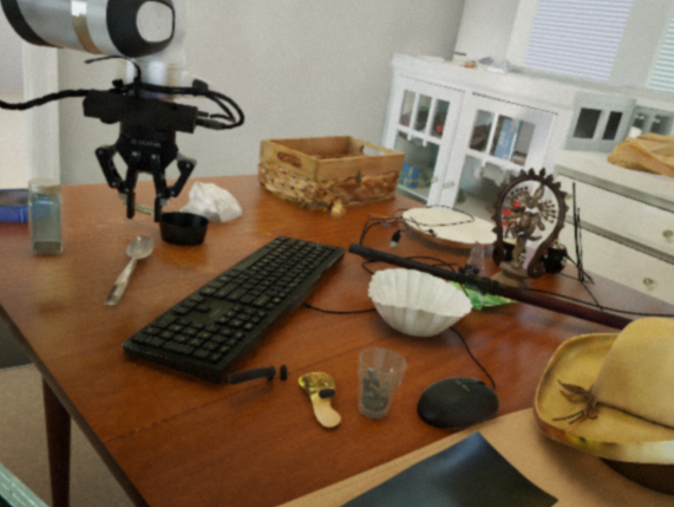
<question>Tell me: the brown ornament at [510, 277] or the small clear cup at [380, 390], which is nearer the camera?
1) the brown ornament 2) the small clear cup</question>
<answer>2</answer>
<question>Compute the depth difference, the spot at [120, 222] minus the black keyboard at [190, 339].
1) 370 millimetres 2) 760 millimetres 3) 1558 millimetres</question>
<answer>1</answer>
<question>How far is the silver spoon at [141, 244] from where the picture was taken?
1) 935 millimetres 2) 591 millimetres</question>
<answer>1</answer>
